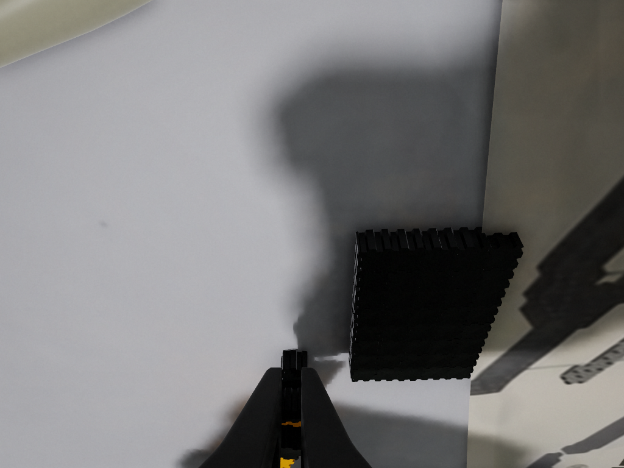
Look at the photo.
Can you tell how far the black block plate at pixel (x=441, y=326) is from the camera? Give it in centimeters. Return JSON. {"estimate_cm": 10.7}
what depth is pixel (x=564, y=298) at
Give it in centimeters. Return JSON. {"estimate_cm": 10.6}
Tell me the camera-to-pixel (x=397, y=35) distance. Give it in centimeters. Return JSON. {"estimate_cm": 6.6}
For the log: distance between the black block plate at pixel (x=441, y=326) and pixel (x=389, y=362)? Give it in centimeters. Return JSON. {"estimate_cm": 1.9}
